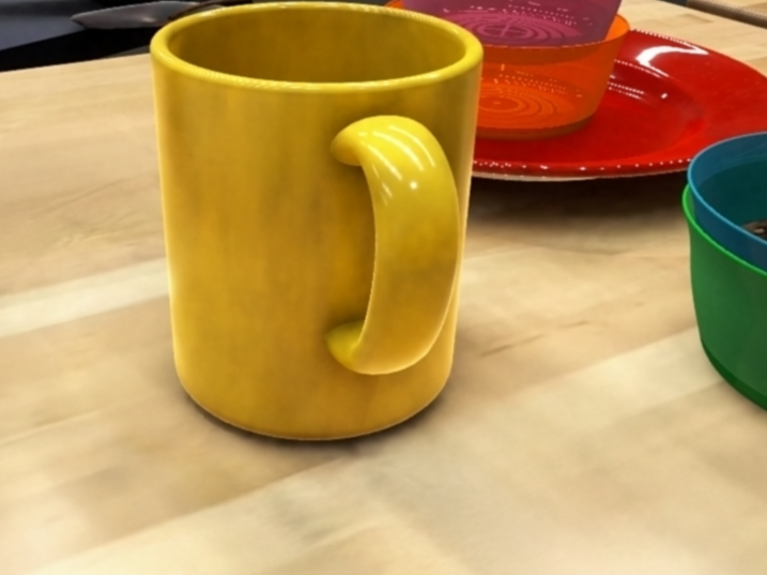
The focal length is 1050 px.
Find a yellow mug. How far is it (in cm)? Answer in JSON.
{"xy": [327, 116], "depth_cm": 24.1}
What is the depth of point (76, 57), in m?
0.969
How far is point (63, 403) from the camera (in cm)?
29.6
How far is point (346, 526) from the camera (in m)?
0.252
